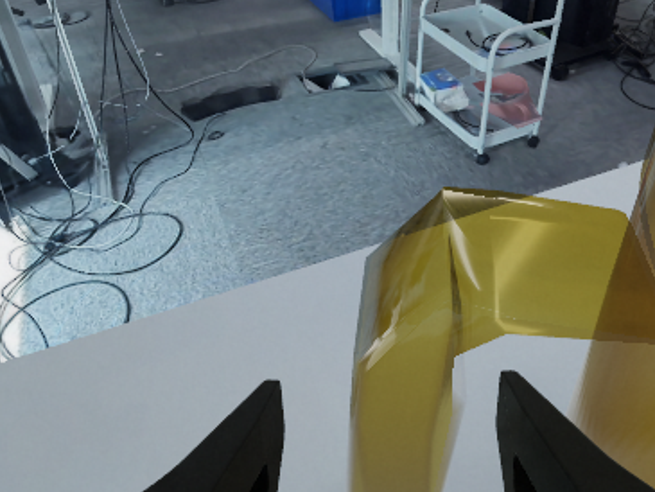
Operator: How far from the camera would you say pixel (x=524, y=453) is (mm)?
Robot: It's 89mm away.
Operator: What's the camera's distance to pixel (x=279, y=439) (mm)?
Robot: Maybe 113mm.
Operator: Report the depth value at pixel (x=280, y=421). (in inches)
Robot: Maybe 4.5in.
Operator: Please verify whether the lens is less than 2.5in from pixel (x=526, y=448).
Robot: No
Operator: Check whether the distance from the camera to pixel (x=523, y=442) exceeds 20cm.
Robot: No
